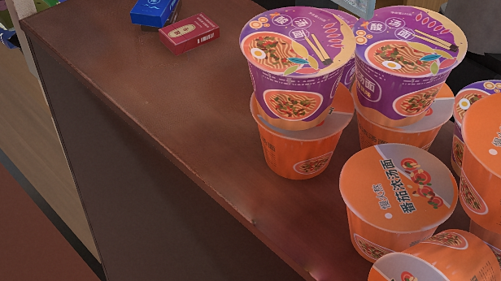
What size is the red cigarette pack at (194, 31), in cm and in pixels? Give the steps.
True span ≈ 9.4 cm
Endpoints: (164, 43), (215, 23)
Apparent span = √((215 − 164)² + (43 − 23)²) = 55 px
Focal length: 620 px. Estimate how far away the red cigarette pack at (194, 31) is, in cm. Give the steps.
Depth = focal length × true span ÷ apparent span = 620 × 9.4 ÷ 55 = 106.0 cm
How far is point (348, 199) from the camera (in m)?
0.705
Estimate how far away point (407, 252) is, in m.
0.657
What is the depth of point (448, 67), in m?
0.696
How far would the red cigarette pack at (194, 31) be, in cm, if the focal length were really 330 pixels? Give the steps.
Depth = focal length × true span ÷ apparent span = 330 × 9.4 ÷ 55 = 56.4 cm
